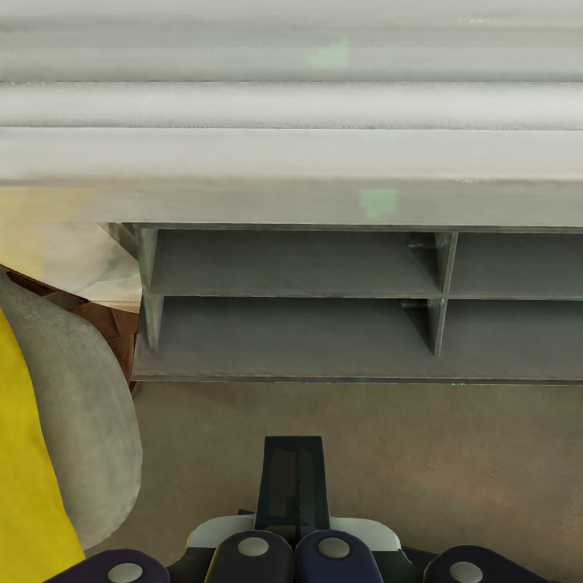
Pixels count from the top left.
How far does the camera sit from point column 442, row 557? Answer: 10 cm
Of point column 57, row 196 and point column 134, row 260, which is a longer way from the camera? Answer: point column 134, row 260
Would point column 152, row 1 be more than 4 cm from the camera in this shot? True or false? Answer: true
How far does the camera sit from point column 77, row 212? Answer: 14 cm
For this image, determine the depth of point column 185, row 443. Answer: 95 cm
Please estimate how far point column 152, row 1 lies from point column 185, row 443. Answer: 89 cm
